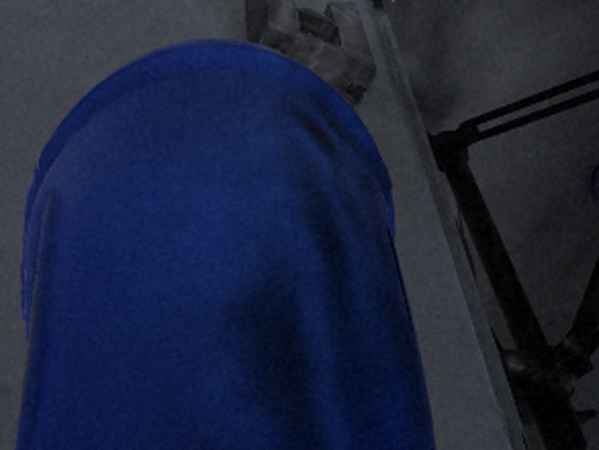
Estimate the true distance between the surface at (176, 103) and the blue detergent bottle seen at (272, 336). 4.1 centimeters
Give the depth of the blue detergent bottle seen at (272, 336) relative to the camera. 11.6 centimeters
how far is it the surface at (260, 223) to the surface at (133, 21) 34.4 centimeters
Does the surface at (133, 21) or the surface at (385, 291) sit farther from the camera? the surface at (133, 21)
